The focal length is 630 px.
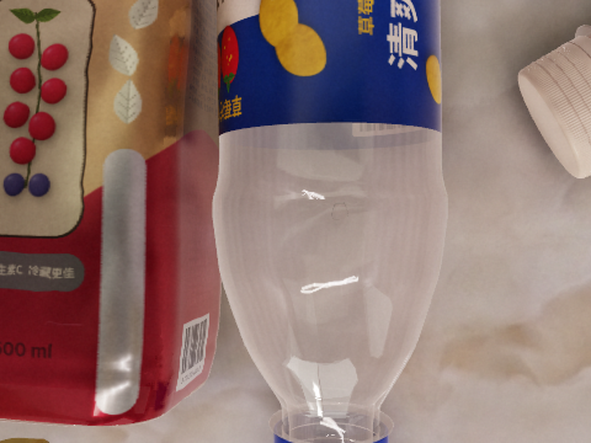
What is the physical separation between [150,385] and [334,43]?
8.7 cm

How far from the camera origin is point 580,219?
7.34 inches

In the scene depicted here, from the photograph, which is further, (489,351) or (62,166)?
(489,351)

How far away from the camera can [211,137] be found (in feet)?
0.579

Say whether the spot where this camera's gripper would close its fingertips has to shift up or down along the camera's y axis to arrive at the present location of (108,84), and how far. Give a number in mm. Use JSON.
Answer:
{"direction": "up", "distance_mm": 68}

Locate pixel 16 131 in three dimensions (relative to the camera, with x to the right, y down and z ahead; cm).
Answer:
(-6.4, -2.1, 14.2)

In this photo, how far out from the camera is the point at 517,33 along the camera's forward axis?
18.9cm

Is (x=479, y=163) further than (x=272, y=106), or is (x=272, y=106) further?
(x=479, y=163)

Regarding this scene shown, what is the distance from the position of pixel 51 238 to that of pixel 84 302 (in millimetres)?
16

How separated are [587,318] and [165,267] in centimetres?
12.5

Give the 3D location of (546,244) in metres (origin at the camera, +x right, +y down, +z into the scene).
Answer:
(0.075, 0.007, 0.188)

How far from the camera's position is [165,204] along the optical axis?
0.477 feet

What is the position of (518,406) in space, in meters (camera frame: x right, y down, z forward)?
(0.067, 0.056, 0.189)

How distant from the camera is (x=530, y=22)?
7.40 inches

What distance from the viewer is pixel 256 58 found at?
143 mm

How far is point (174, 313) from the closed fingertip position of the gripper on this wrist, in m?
0.063

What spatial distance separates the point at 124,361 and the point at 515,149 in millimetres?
127

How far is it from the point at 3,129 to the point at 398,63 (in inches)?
3.58

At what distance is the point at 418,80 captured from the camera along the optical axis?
0.144m

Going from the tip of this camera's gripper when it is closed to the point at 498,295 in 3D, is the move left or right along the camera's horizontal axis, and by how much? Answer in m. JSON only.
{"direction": "right", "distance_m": 0.064}

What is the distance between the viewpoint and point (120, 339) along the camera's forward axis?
0.139 metres

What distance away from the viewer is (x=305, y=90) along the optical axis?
13.7 centimetres

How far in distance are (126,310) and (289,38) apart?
0.070 metres

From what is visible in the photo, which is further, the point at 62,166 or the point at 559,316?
the point at 559,316

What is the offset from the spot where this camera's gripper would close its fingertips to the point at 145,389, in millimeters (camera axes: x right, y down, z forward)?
(-32, 1, 50)
